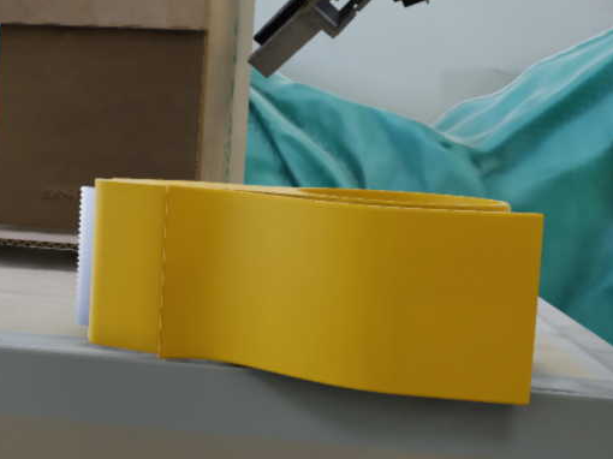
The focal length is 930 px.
The distance between the lens and the yellow tape dispenser is 12.5 inches.
